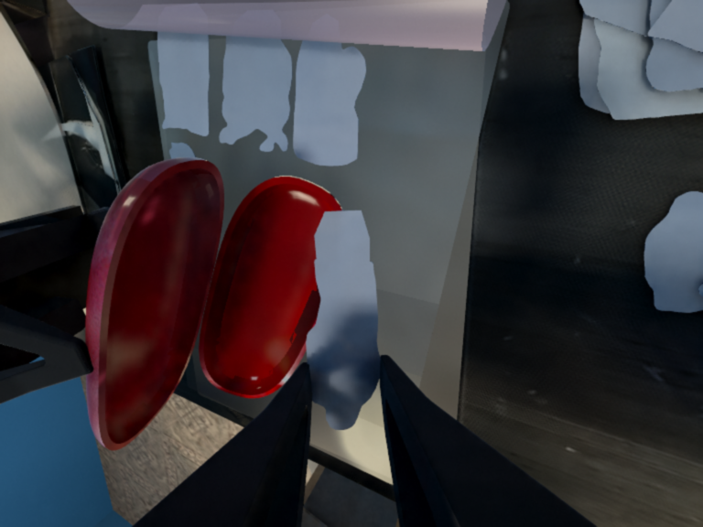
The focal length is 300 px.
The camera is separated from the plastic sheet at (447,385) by 18 centimeters.
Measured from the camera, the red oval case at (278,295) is 20 centimeters away.
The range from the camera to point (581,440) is 16 centimeters.
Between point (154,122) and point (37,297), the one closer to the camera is point (37,297).
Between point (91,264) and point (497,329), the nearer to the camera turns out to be point (91,264).
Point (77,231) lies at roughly 17 centimeters from the camera.
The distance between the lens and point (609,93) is 12 centimeters.
